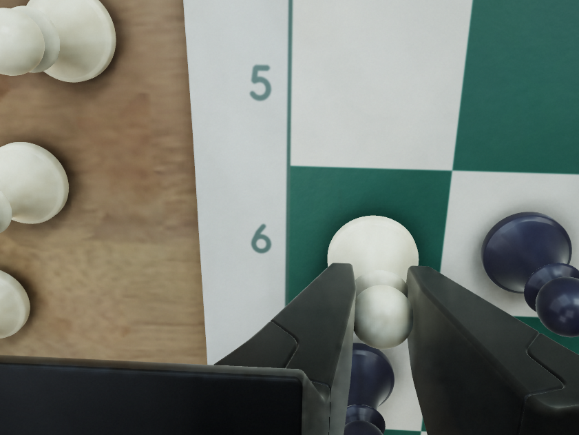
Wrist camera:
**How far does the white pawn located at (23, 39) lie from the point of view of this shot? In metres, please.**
0.096

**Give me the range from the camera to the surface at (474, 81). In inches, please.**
4.8

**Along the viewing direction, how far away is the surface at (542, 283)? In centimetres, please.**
11.2

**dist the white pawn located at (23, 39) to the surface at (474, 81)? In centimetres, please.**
9.1

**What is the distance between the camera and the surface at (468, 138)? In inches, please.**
5.0

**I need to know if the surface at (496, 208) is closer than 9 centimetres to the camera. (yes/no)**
No

